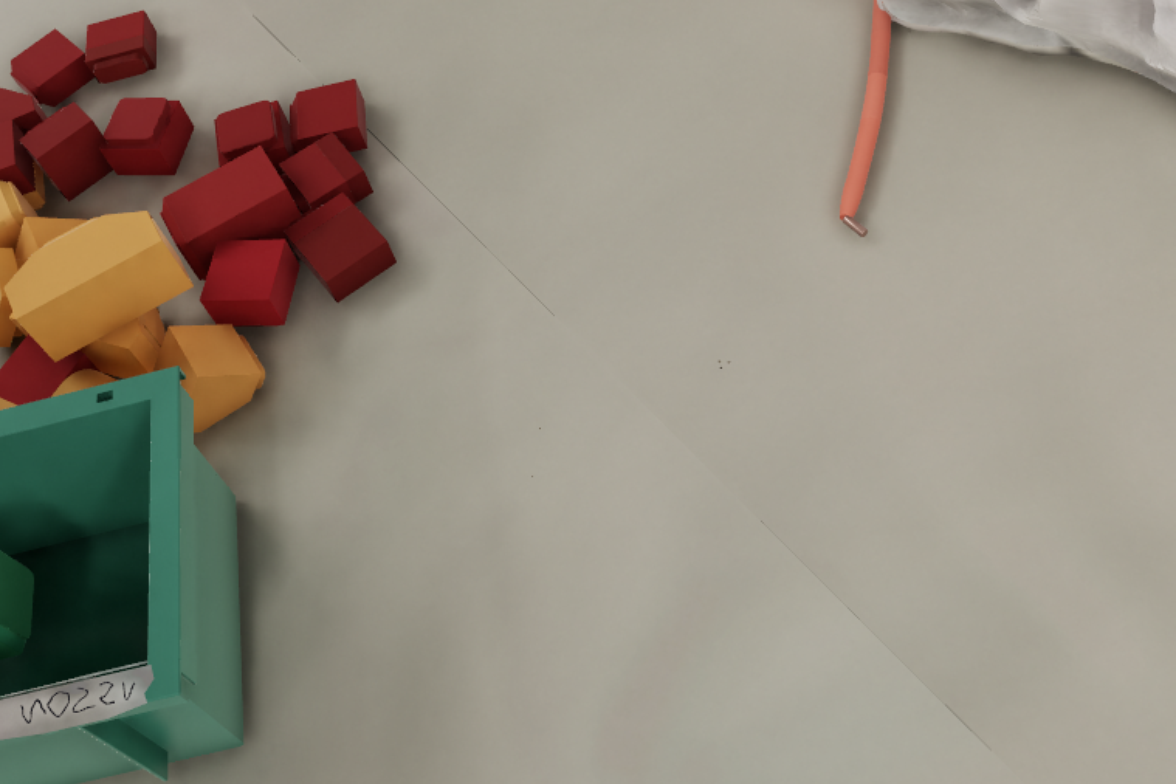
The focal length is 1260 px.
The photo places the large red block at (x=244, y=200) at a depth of 54.6 cm.
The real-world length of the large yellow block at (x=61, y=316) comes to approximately 6.5 cm.
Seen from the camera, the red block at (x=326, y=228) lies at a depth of 54.9 cm.
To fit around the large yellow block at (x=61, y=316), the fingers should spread 4.4 cm.
